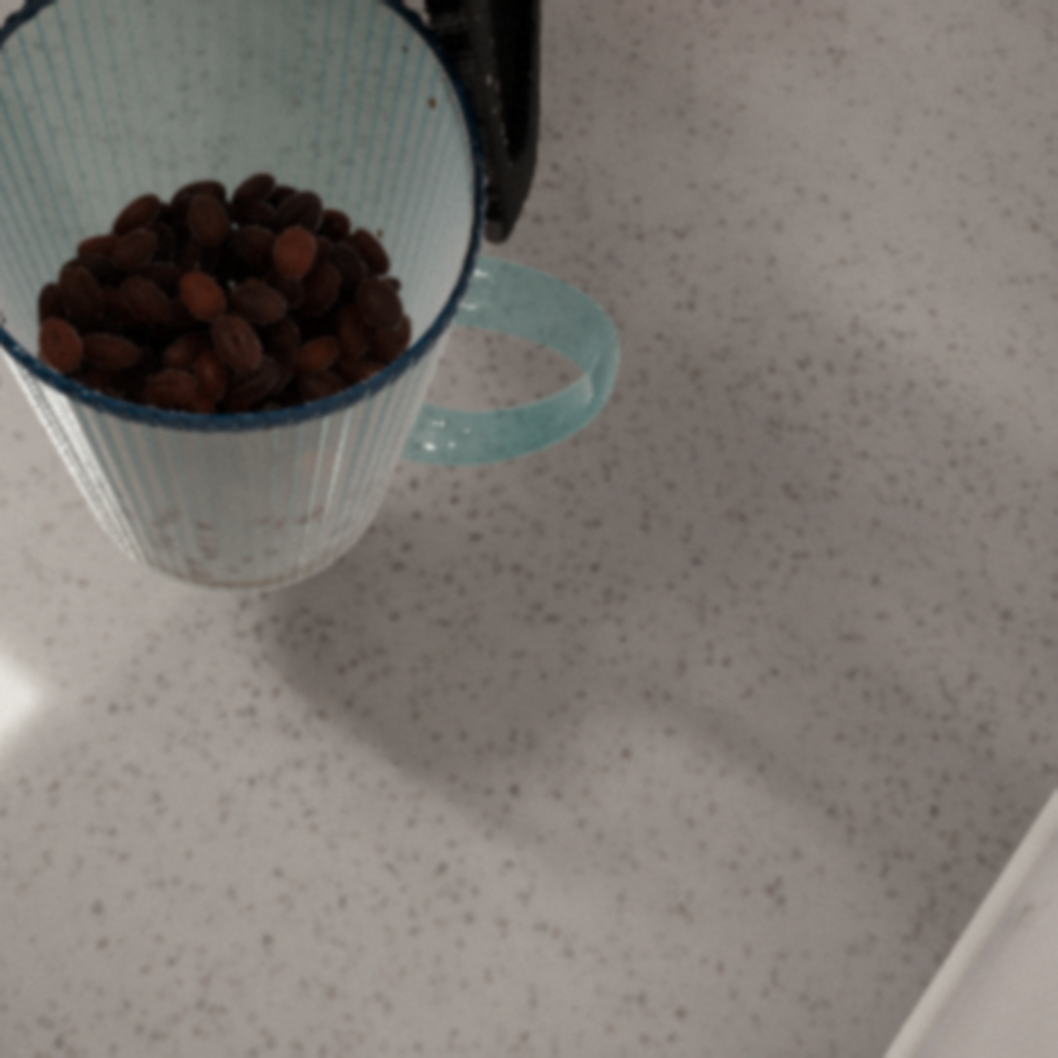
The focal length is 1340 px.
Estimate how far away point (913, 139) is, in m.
0.44
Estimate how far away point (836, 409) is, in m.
0.40
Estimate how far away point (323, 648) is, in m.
0.37
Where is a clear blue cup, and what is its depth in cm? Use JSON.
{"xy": [249, 519], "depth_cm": 23.6}
